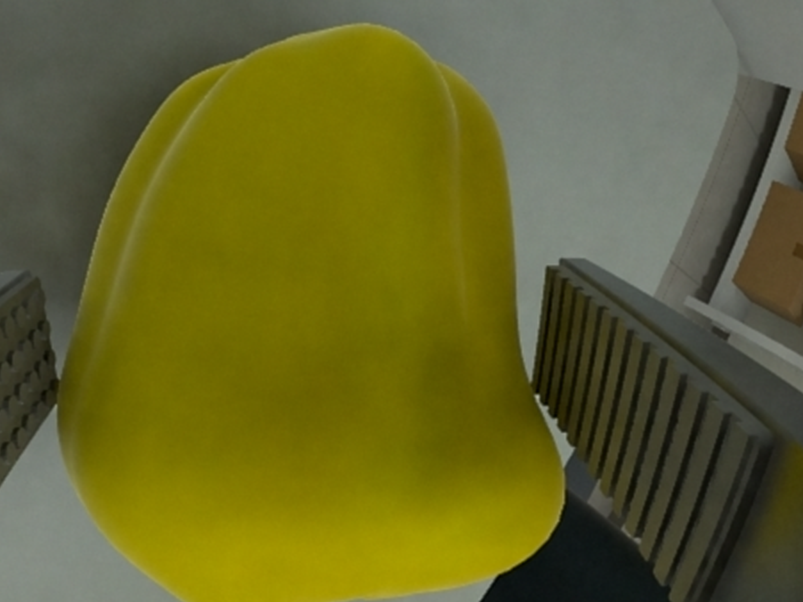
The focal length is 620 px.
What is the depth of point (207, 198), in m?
0.07
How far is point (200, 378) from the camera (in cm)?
6.5
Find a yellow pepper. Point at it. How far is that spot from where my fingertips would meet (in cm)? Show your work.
Where the fingertips would meet: at (295, 307), depth ≈ 10.6 cm
Yellow pepper: at (360, 264), depth ≈ 6.0 cm
Forward = object depth − fingertip depth = 6.0 − 10.6 = -4.6 cm
Right of the fingertips ≈ 0.8 cm
Down from the fingertips ≈ -0.1 cm
Distance = √(forward² + right² + down²) = √((-4.6)² + 0.8² + (-0.1)²) = 4.7 cm
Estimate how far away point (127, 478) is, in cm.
6.8
